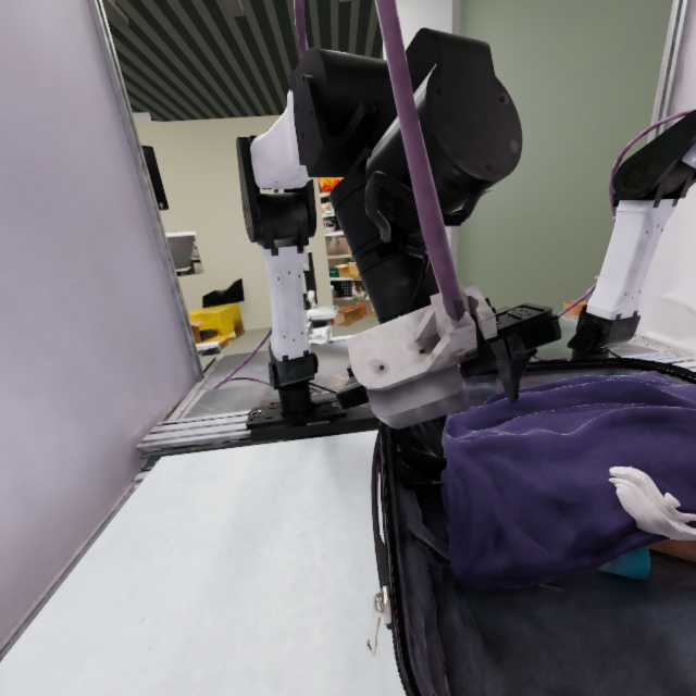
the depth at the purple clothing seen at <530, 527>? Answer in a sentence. Seen from the camera, the purple clothing seen at <530, 527> lies at a depth of 26.8 centimeters.
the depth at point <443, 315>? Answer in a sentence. The depth of point <443, 315> is 11.7 centimeters.
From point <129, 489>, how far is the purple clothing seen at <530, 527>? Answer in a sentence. distance from point <129, 489> to the purple clothing seen at <530, 527> is roughly 57.4 centimeters
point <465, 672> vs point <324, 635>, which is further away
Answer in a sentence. Between point <465, 672> and point <324, 635>, the object deeper in the scene is point <324, 635>.
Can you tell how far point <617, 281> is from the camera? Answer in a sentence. From where the picture was taken, point <617, 281> is about 54.5 centimeters away.
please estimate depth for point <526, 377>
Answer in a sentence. The depth of point <526, 377> is 47.5 centimeters.
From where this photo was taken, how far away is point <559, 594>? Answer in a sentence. Point <559, 594> appears at a camera distance of 26.0 centimeters.
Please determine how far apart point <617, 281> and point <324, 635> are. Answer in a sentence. The segment joining point <617, 281> and point <324, 635> has a length of 67.4 centimeters.
